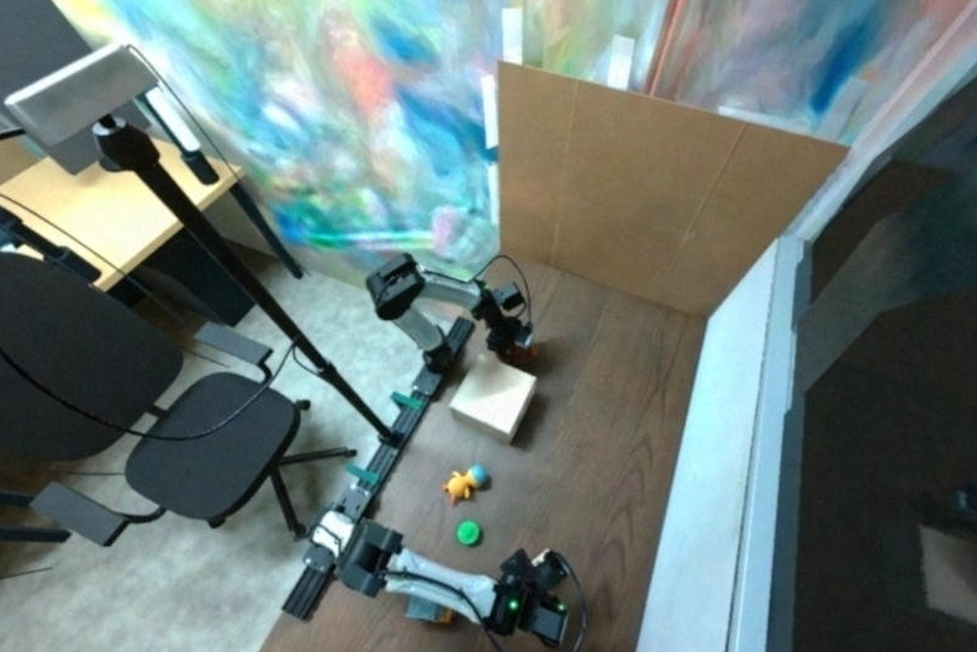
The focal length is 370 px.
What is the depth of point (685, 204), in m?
0.99
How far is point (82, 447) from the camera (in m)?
1.13
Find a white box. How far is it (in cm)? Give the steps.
Pixel: (491, 413)
Endpoints: (477, 430), (507, 365)
Span in the image = √((507 − 477)² + (430 − 365)²) = 72 px
Actual span ≈ 20.3 cm
Depth = focal length × actual span / span in the image = 370 × 20.3 / 72 = 104.3 cm
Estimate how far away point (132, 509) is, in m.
1.64
